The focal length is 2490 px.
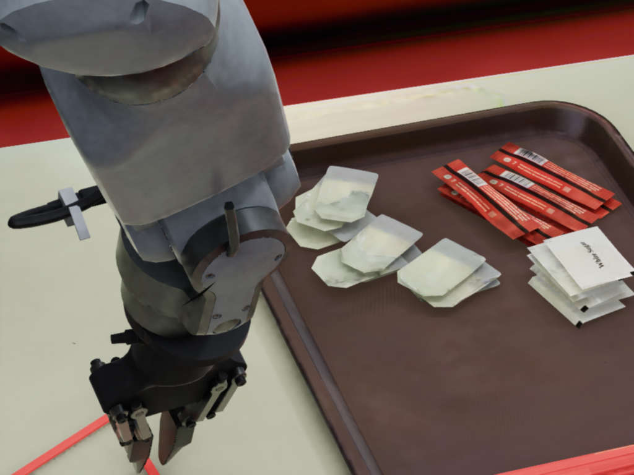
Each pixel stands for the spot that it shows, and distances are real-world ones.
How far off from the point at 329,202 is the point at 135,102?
27.51 inches

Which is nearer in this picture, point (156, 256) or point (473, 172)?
point (156, 256)

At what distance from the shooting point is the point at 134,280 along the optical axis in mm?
1358

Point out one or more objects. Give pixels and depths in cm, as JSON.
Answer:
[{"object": "coffee stick", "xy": [487, 198], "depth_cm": 177.9}, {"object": "red stirrer", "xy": [573, 465], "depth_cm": 158.6}, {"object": "sugar sachet", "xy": [571, 248], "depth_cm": 171.0}, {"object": "tea bag", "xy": [350, 202], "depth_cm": 176.3}]

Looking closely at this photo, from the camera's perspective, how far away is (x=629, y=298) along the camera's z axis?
1725 mm

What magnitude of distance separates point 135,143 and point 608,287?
659mm

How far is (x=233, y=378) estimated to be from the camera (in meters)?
1.490

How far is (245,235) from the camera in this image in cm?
127.6

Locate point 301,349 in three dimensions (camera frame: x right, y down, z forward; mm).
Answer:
(-10, 74, 1647)

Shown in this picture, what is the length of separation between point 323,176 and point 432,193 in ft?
0.267

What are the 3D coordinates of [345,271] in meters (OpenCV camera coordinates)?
(0.020, 0.024, 1.723)

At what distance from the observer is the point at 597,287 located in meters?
1.699

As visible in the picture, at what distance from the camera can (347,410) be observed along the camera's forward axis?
1.625 metres

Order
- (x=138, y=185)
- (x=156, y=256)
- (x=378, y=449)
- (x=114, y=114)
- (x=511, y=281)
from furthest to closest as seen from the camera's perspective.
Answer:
1. (x=511, y=281)
2. (x=378, y=449)
3. (x=156, y=256)
4. (x=138, y=185)
5. (x=114, y=114)

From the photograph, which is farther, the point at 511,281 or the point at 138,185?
the point at 511,281

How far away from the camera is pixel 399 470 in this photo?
1.586 meters

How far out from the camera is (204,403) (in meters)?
1.503

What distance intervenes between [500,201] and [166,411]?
1.155 feet
